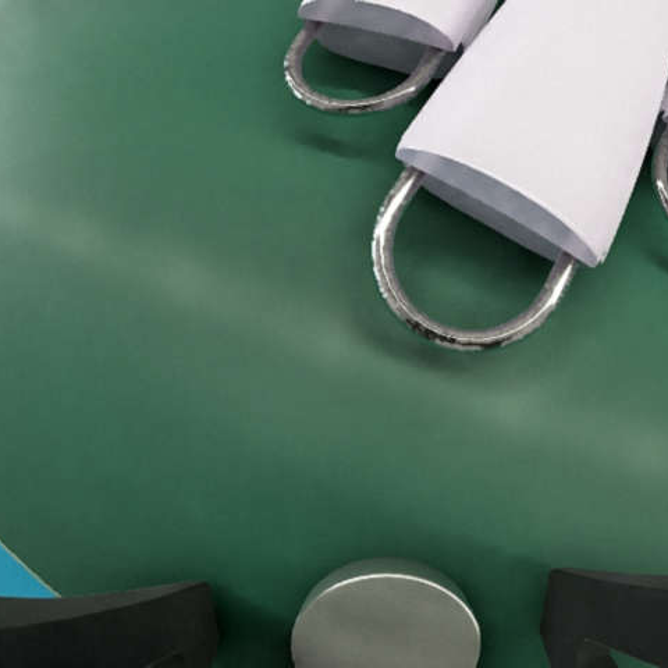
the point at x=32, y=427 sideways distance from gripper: left: 7.6 cm
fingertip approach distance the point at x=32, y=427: 0.8 cm
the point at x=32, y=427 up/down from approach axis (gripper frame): up: 2.8 cm
